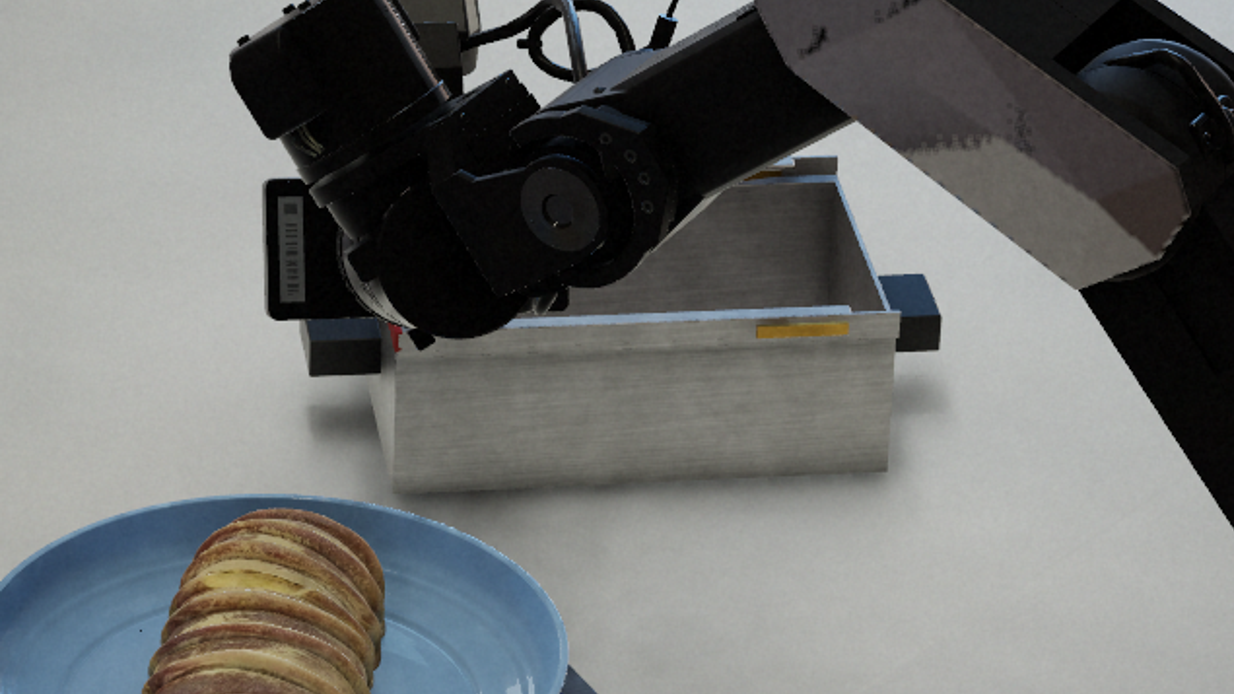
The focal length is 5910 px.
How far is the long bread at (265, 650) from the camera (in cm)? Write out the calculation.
Real size ~ 7.0 cm
Edges: (161, 631), (374, 670)
Size in pixels = sqrt((374 - 161)**2 + (670 - 631)**2) = 217 px
Distance = focal length * real size / size in pixels = 5910 * 7.0 / 217 = 190.6 cm
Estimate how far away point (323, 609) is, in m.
1.93
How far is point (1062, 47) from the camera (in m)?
1.85
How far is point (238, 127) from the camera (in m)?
2.49
